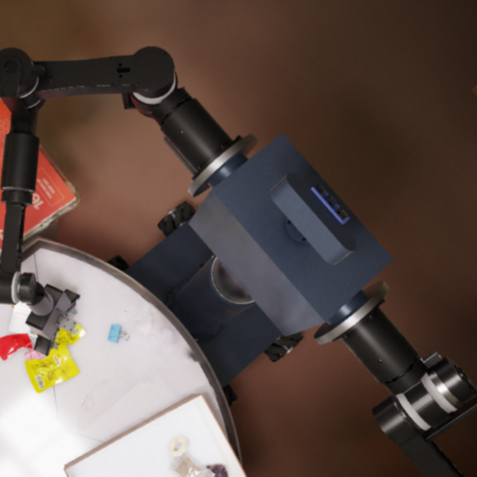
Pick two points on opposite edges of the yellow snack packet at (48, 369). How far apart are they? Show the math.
Physical span ≈ 10.6 cm
Edge pixels: (29, 378), (72, 358)
Apparent span = √((72 - 29)² + (378 - 358)²) = 47 px
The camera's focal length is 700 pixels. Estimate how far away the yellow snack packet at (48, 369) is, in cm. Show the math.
Distance = focal length × physical span / apparent span = 700 × 10.6 / 47 = 157.9 cm
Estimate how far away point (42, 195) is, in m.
1.818
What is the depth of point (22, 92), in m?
1.246
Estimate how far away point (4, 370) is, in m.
1.624
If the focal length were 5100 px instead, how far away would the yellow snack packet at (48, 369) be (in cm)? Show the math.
Distance = focal length × physical span / apparent span = 5100 × 10.6 / 47 = 1150.2 cm
